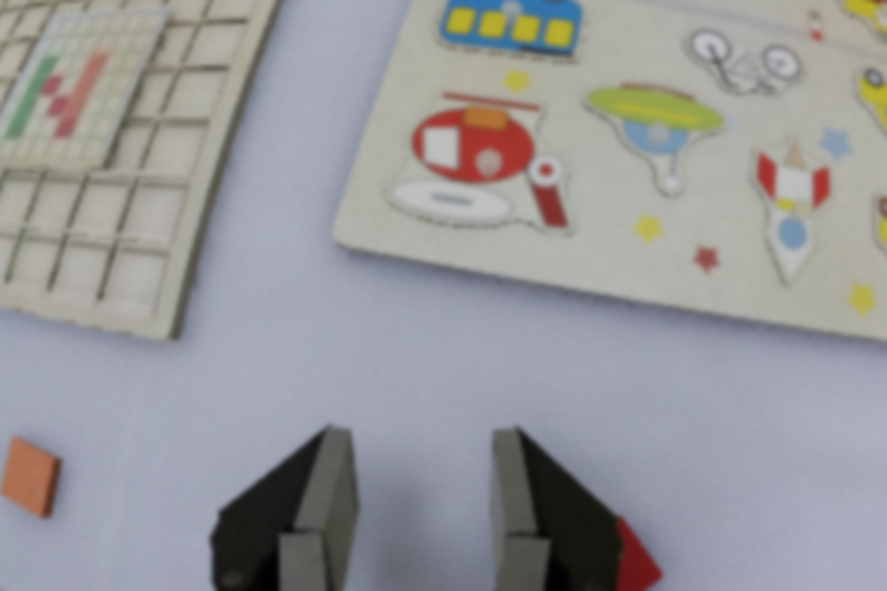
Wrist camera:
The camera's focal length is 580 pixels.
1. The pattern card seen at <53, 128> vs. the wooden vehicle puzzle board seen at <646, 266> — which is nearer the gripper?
Nearer: the wooden vehicle puzzle board
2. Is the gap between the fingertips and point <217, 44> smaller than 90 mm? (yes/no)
No.
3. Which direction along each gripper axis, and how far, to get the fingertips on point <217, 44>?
Shift 101 mm to the left, 115 mm up and 142 mm forward.
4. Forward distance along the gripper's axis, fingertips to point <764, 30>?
Around 131 mm to go.
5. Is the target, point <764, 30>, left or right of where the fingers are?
Right, I think.
